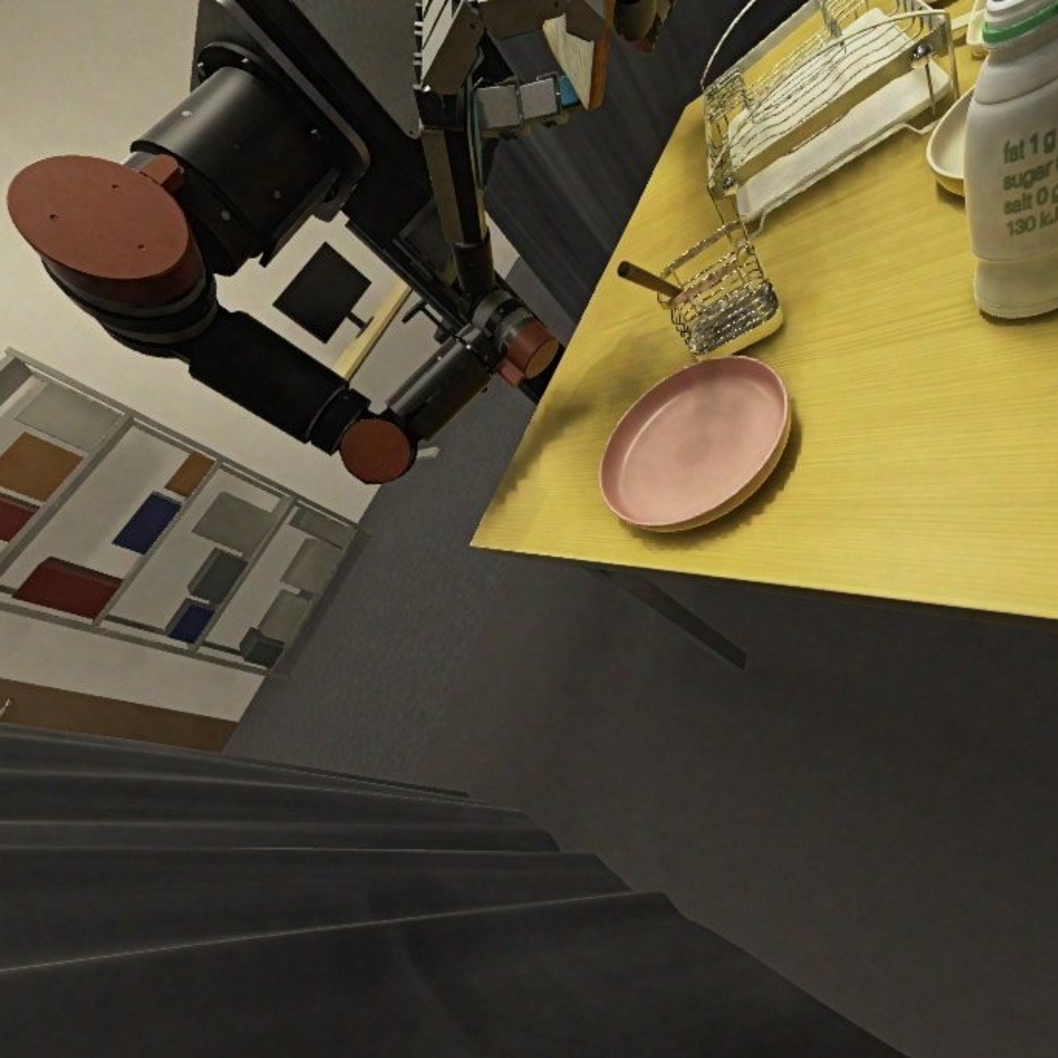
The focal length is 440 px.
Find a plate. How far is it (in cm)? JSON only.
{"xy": [648, 469], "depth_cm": 50.3}
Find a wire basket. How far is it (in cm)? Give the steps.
Location: (730, 328)
Endpoints: (692, 247), (745, 346)
Size in the image = sqrt((745 - 692)**2 + (346 - 247)**2) = 112 px
Physical size ~ 12.4 cm
Distance = focal length * physical size / size in the image = 440 * 12.4 / 112 = 48.7 cm
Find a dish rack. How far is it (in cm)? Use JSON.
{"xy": [885, 73], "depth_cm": 47.3}
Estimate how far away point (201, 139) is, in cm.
47.1
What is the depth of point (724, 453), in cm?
44.4
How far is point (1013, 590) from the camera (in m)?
0.26
